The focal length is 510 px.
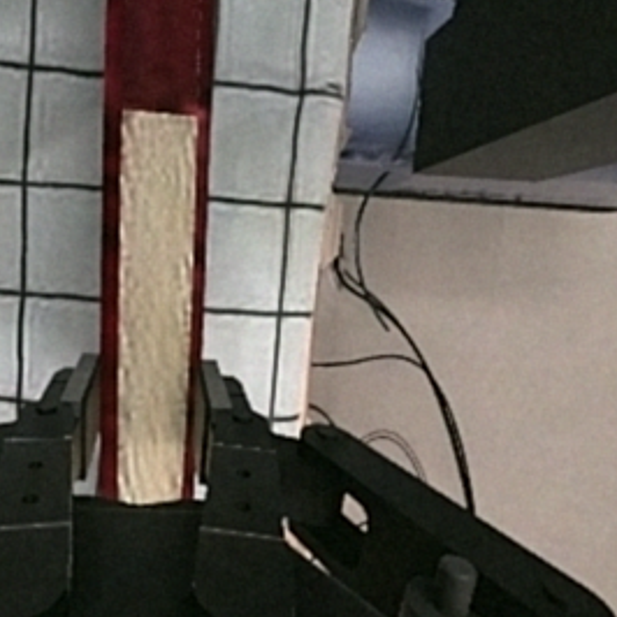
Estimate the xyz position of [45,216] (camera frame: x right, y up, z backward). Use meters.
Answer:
(-0.117, 0.040, -0.196)

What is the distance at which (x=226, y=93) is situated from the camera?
213 mm

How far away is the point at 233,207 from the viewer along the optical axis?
0.22 m

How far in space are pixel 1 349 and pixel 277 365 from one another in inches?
4.88

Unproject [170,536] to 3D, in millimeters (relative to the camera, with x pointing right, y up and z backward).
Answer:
(-23, -35, -74)

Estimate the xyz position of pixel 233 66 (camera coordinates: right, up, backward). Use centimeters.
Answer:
(-3.8, 10.2, -21.3)

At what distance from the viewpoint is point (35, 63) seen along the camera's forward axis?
0.19 meters

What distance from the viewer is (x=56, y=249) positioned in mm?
199

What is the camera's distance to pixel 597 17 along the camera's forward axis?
0.38 metres

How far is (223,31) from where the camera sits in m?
0.21

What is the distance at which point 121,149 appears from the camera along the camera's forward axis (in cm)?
13.3

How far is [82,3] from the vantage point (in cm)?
19.2

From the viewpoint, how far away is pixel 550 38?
1.380 feet
